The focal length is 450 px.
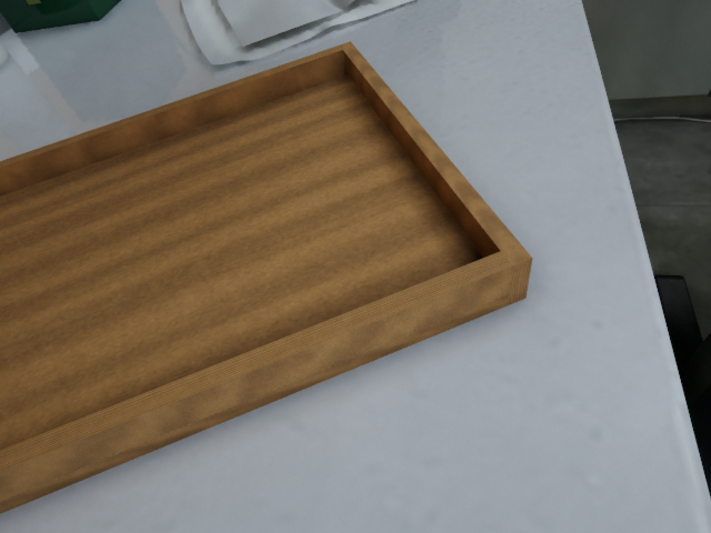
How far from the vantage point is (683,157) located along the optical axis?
1.366 metres

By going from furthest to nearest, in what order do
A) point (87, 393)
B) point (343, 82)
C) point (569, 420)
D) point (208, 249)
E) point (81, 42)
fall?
point (81, 42) > point (343, 82) > point (208, 249) > point (87, 393) > point (569, 420)

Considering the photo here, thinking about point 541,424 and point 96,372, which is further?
point 96,372

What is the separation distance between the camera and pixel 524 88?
27.1 cm

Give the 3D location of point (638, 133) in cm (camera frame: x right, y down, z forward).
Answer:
(92.7, -43.5, 146.9)

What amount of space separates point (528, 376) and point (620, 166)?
0.123 meters

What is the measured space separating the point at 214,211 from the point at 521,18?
26.1 centimetres

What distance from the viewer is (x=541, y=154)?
231 millimetres

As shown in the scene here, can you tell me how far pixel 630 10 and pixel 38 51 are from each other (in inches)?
56.21

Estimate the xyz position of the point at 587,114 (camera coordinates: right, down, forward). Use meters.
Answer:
(0.126, -0.082, 0.245)

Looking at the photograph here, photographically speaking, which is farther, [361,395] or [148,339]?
[148,339]

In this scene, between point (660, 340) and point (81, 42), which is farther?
point (81, 42)

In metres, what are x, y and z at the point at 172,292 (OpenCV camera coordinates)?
(-0.083, 0.012, 0.208)

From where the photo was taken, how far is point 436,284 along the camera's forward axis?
0.162 metres

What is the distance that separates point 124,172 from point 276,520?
22.4 cm

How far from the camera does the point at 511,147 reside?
0.786 ft

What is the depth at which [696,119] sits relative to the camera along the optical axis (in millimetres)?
1445

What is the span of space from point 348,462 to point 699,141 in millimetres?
1705

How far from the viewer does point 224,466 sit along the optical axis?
0.527ft

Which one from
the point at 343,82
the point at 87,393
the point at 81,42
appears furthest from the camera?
the point at 81,42

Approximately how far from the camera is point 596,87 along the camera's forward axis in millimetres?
259

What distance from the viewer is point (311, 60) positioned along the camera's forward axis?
0.291 meters

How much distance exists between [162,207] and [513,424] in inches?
8.09
